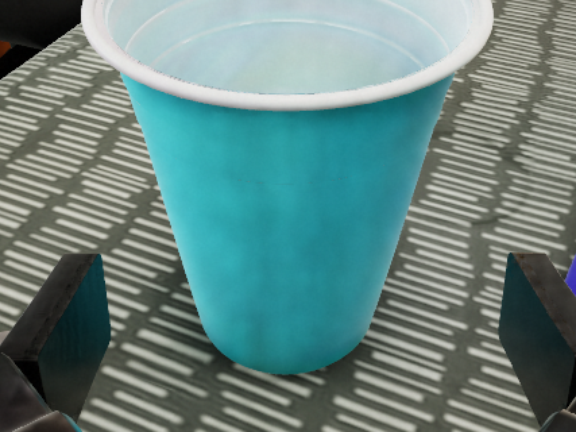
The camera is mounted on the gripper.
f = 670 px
Operator: Could you estimate how far the spot at pixel (33, 151) is from the camera?
(A) 30.6 centimeters (B) 55.0 centimeters
Robot: (A) 30.6 centimeters
Operator: What distance separates the spot at pixel (263, 87) from the camera?
(A) 7.4 centimeters (B) 39.0 centimeters (C) 22.4 centimeters (D) 12.8 centimeters
Robot: (C) 22.4 centimeters
Operator: What's the z-distance of the spot at pixel (286, 12) from the camera?
(A) 21.0 centimeters (B) 13.6 centimeters
Robot: (A) 21.0 centimeters
Operator: the depth at the spot at pixel (378, 223)?
(A) 11.9 centimeters (B) 8.0 centimeters (C) 17.6 centimeters
Robot: (C) 17.6 centimeters
Operator: Checking: how far is the spot at pixel (145, 208) from my camera right now?
(A) 27.9 centimeters (B) 14.3 centimeters (C) 106.0 centimeters (D) 54.4 centimeters
Robot: (A) 27.9 centimeters
Operator: Tell me how far into the scene the spot at pixel (33, 207) sits, measured from the camera.
(A) 27.9 centimeters (B) 16.0 centimeters
Robot: (A) 27.9 centimeters
